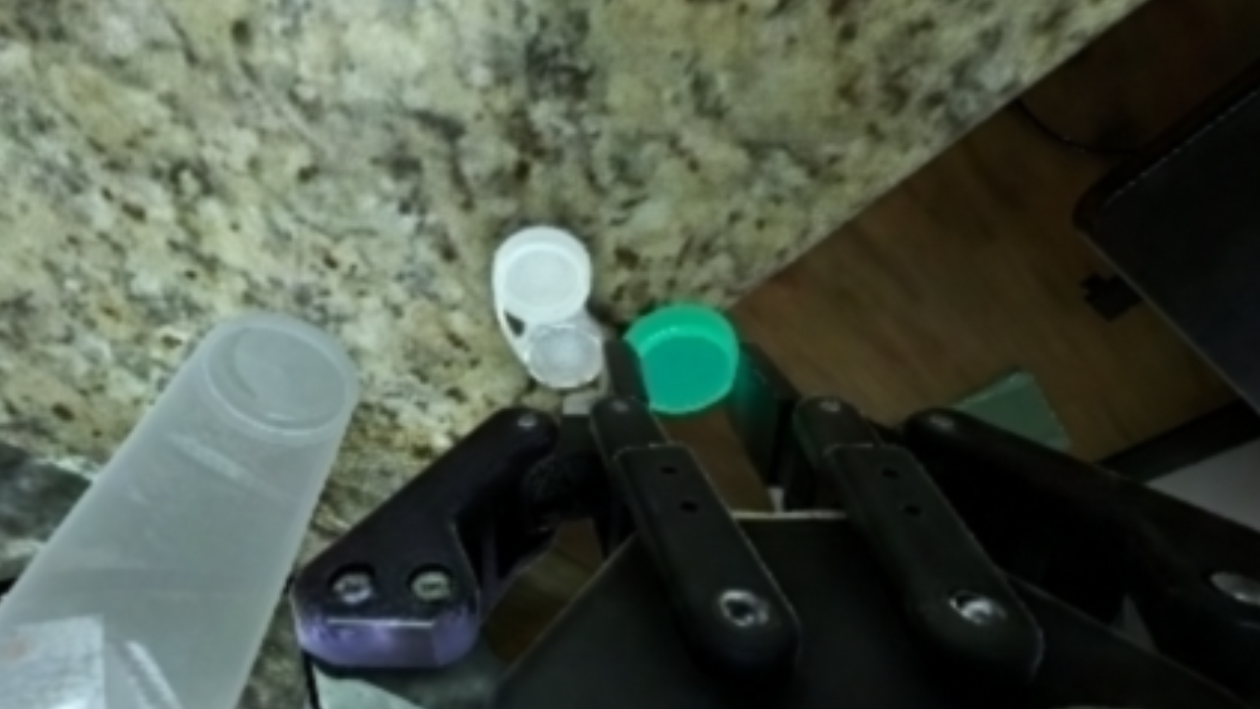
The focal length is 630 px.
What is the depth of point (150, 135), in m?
0.185
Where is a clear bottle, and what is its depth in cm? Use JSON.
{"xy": [174, 644], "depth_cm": 13.5}
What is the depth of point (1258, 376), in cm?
38.1
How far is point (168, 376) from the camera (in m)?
0.242
